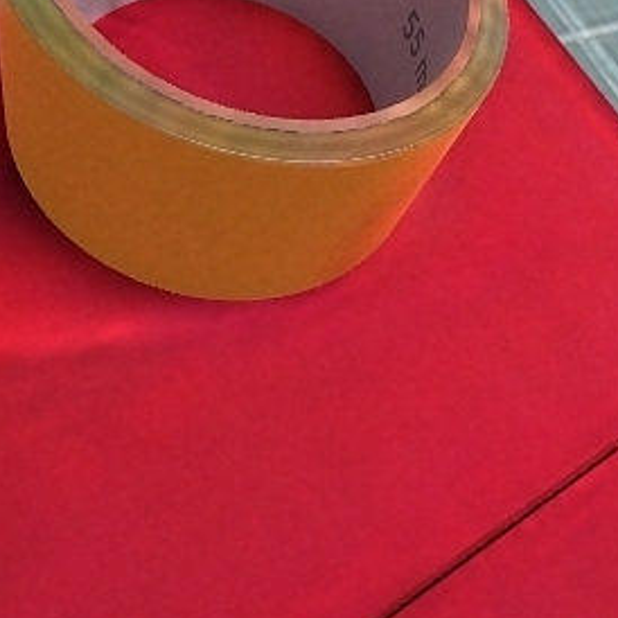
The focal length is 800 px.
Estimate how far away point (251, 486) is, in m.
0.147
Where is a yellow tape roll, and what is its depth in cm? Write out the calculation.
Location: (323, 199)
Edges: (0, 61), (507, 11)
Span in the image = sqrt((507 - 0)**2 + (61 - 11)**2) = 509 px
Physical span ~ 9.1 cm
Distance from the camera = focal length * physical span / span in the image = 800 * 9.1 / 509 = 14.3 cm
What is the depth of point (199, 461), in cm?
14.7
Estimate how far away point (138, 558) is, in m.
0.136
